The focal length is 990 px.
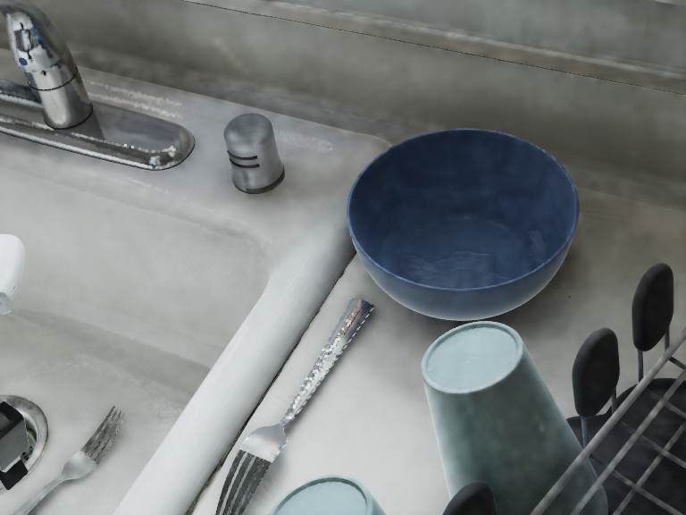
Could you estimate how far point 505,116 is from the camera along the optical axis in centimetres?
82.7

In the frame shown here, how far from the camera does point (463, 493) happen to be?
1.597 ft

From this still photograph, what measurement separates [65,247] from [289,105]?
0.842 feet

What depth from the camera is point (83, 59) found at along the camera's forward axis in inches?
40.06

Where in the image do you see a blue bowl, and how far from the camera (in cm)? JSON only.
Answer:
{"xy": [438, 258], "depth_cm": 77.3}

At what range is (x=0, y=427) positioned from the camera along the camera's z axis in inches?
27.52

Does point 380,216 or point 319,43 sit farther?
point 319,43

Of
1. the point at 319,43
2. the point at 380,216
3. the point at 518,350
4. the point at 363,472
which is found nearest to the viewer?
the point at 518,350

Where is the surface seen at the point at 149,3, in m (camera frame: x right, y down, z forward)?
(-0.181, -0.238, 0.926)

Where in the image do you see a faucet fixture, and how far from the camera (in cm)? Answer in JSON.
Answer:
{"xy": [29, 26], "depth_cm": 82.9}

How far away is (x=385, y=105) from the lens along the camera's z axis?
2.888 ft

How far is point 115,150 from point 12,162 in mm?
108

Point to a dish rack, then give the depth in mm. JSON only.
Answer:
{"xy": [595, 355], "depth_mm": 540}

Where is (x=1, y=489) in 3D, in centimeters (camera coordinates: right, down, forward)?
(-31.2, 21.2, 90.4)

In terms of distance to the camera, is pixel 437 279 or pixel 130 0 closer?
pixel 437 279

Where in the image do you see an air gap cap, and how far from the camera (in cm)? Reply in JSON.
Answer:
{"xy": [265, 169], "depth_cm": 83.1}

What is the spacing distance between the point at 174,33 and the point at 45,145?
0.161 meters

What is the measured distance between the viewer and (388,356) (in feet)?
2.366

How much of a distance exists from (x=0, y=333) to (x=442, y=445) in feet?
2.119

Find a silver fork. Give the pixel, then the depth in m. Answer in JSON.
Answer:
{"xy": [267, 450], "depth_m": 0.656}

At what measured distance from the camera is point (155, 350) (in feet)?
3.187

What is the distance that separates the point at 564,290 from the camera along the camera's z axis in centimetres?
74.5
